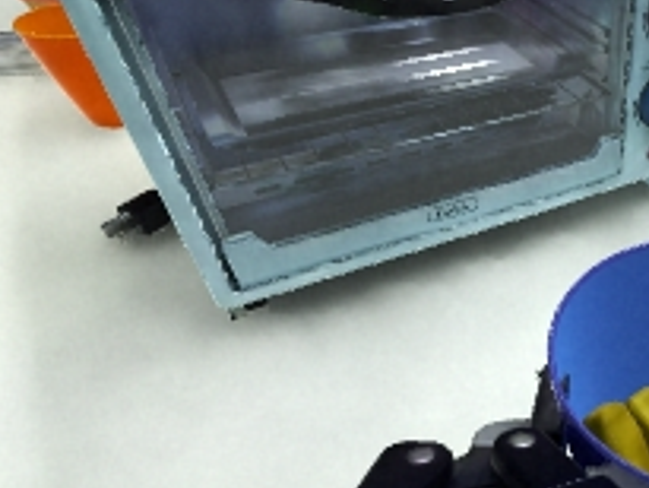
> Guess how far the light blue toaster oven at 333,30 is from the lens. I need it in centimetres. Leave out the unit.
32.1
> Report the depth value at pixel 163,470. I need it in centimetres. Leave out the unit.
34.7
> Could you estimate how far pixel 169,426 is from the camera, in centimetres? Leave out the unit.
36.9
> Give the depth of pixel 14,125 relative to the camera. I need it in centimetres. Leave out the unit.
69.2
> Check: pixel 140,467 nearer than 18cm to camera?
no
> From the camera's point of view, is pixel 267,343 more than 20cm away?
yes
